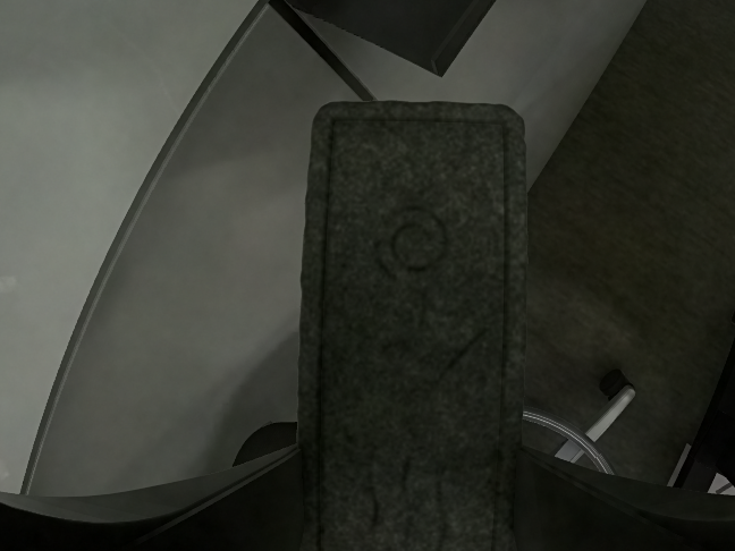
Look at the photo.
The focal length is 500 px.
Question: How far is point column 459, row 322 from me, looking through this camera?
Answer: 10.4 cm.

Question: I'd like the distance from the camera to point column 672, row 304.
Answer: 89.6 cm.

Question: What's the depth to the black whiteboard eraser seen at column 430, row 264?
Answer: 10.5 cm.

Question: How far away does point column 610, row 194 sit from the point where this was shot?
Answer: 95.1 cm.

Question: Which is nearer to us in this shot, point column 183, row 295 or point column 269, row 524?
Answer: Point column 269, row 524.

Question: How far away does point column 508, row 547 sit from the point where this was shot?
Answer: 9.7 cm.

